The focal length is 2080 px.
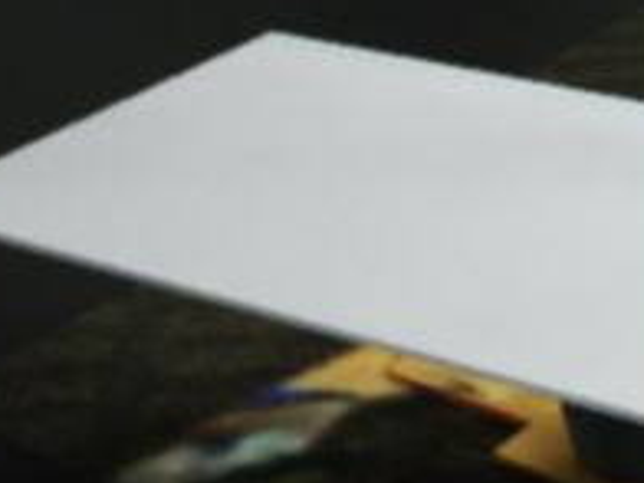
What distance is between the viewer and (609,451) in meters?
2.144

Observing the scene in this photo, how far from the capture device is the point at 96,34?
353.3 cm

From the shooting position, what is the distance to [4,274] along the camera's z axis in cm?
277.9

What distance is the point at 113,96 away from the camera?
328.3 centimetres
